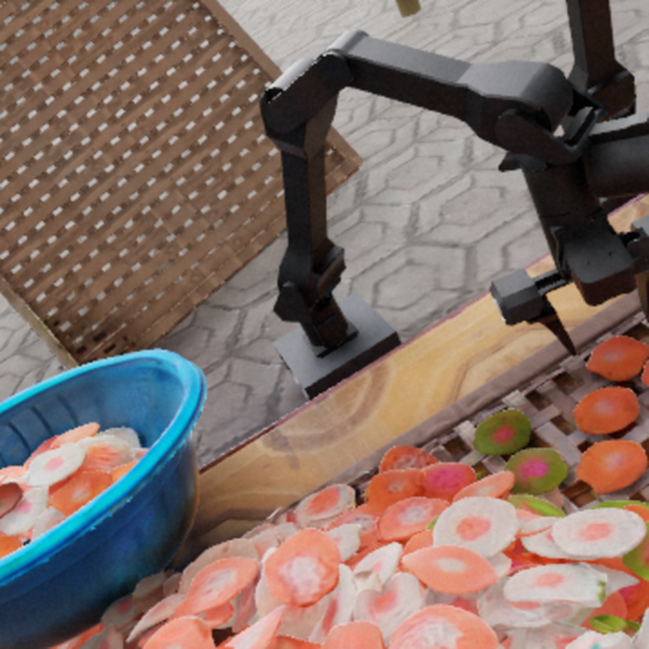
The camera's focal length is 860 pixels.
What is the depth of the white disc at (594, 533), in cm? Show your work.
Actual size ≈ 6.7 cm
Edges: (553, 538), (647, 528)
Apparent size = √((647 − 553)² + (538 − 528)²) = 95 px
Depth = focal length × actual size / apparent size = 860 × 6.7 / 95 = 60.7 cm
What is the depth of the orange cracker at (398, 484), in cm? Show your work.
Actual size ≈ 6.5 cm
Edges: (364, 502), (424, 472)
Apparent size = √((424 − 364)² + (502 − 472)²) = 67 px
Depth = focal length × actual size / apparent size = 860 × 6.5 / 67 = 83.4 cm
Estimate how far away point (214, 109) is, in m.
1.511
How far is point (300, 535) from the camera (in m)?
0.694
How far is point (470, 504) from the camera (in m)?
0.695
